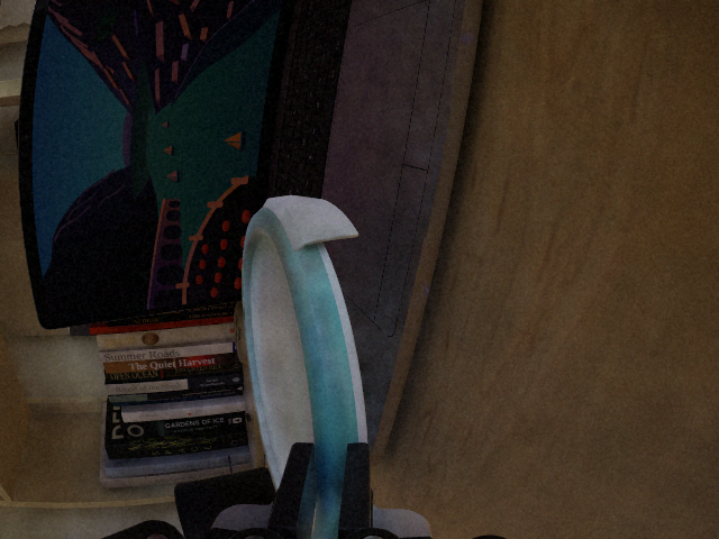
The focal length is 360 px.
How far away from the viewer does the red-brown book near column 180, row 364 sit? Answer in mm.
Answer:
455
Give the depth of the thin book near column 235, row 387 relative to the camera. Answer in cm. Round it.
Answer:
51
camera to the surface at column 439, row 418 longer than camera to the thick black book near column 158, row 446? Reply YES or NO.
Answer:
NO
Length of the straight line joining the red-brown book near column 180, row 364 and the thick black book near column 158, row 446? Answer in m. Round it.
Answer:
0.16
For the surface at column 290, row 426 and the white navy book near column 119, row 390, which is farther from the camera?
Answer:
white navy book near column 119, row 390
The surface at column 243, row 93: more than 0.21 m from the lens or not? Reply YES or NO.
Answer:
YES
